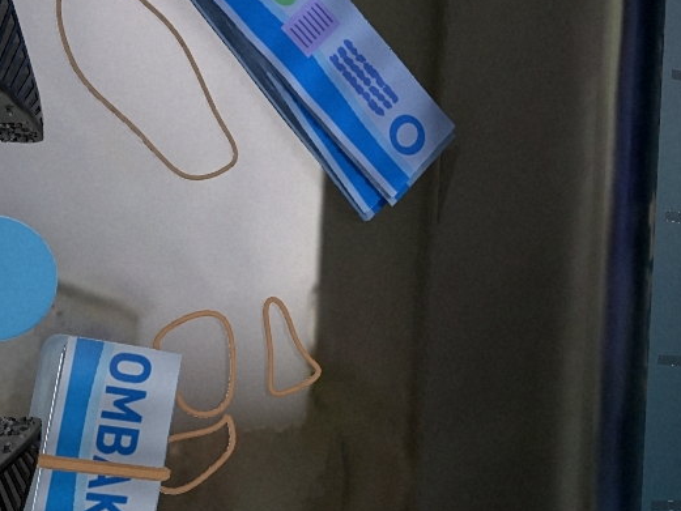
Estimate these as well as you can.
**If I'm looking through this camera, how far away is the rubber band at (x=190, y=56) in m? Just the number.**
0.288

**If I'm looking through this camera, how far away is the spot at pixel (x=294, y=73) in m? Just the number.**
0.285

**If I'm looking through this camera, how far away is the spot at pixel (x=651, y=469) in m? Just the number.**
0.259

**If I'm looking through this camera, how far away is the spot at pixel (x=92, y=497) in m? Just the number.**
0.240

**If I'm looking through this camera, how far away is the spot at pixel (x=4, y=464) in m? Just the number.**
0.163

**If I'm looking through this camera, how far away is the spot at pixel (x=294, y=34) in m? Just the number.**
0.286

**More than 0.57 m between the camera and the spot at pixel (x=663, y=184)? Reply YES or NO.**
NO

